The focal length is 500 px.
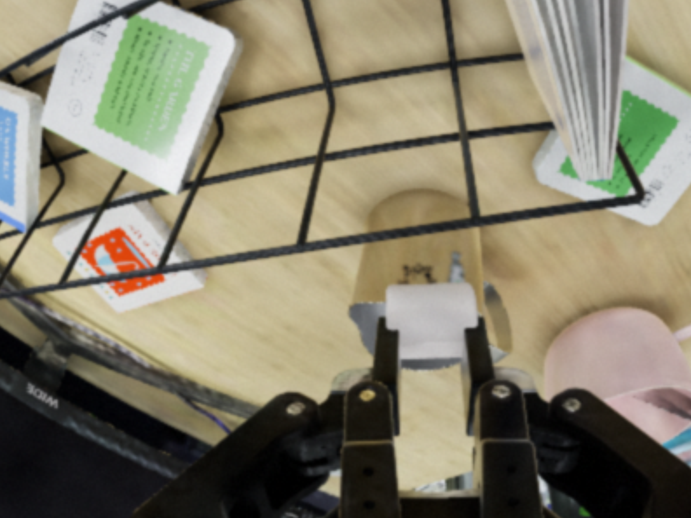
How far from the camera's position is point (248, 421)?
0.392 feet

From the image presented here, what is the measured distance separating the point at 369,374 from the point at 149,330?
348mm

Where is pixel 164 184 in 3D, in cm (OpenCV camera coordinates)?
(-9.5, -3.8, 24.7)

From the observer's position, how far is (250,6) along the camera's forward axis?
0.231 metres

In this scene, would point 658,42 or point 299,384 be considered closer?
point 658,42

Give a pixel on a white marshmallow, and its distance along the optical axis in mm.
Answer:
(442,320), 156 mm

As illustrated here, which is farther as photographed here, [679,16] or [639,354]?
[639,354]

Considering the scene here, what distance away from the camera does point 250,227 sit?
1.101ft

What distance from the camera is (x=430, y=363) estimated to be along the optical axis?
29.0cm

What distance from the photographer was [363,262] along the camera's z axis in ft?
0.908

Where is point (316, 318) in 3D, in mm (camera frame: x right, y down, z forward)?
(-23, 47, 396)

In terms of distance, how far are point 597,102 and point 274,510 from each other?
157mm

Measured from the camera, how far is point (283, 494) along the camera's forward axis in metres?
0.123

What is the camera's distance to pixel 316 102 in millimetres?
267

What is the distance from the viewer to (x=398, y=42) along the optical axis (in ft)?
0.781

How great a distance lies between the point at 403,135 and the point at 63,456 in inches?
15.97

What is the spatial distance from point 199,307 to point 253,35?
23.4 cm

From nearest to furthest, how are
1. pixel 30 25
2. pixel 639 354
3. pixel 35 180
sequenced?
pixel 30 25 → pixel 35 180 → pixel 639 354
